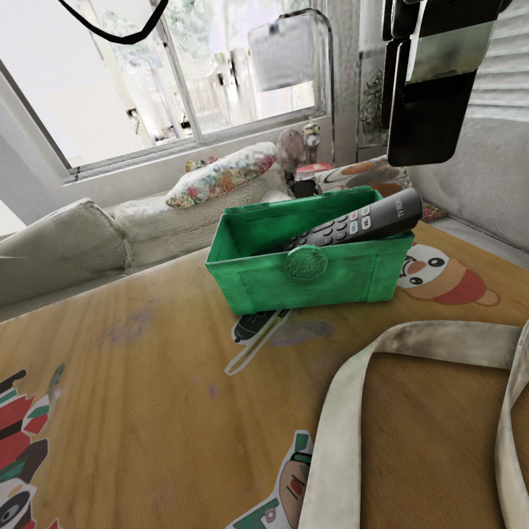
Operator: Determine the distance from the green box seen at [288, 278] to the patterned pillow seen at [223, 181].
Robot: 1301 mm.
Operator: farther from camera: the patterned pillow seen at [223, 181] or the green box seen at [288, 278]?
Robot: The patterned pillow.
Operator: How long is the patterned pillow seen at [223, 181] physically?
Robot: 681 mm.
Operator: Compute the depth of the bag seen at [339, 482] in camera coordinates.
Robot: 108 mm.
